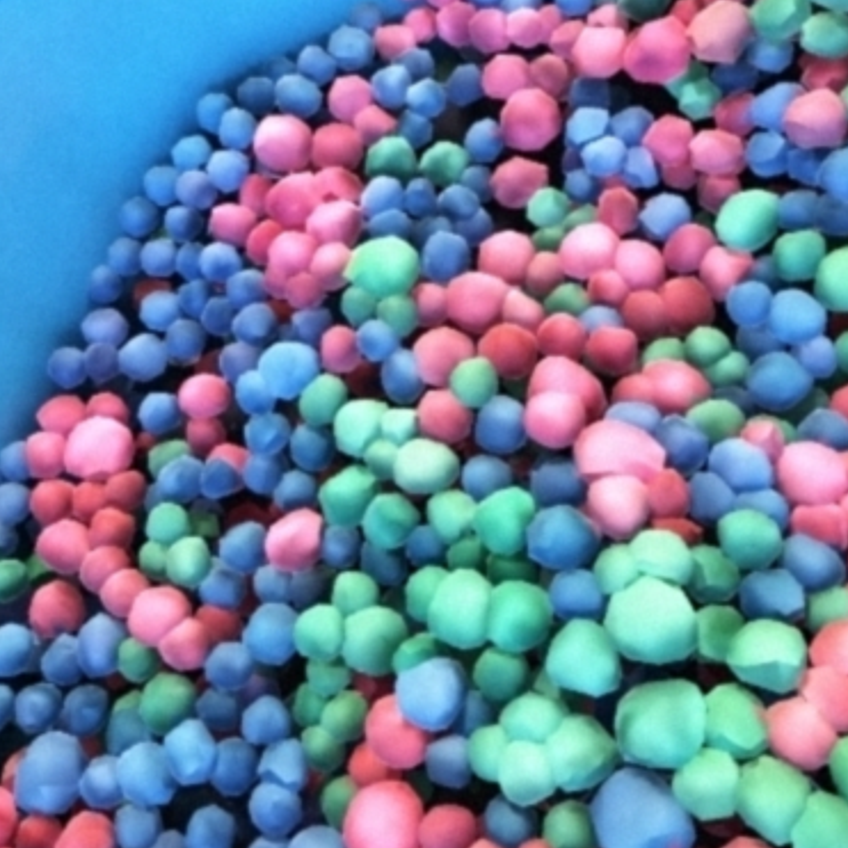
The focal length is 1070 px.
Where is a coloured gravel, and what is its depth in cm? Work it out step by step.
Location: (700, 588)
Edge pixels: (722, 751), (767, 420)
Size in pixels = sqrt((767 - 722)^2 + (751 - 420)^2) = 334 px
Actual size: about 2.6 cm
Depth = focal length * actual size / size in pixels = 1070 * 2.6 / 334 = 8.3 cm
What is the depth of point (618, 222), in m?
0.103
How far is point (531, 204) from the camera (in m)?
0.108
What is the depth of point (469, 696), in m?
0.090
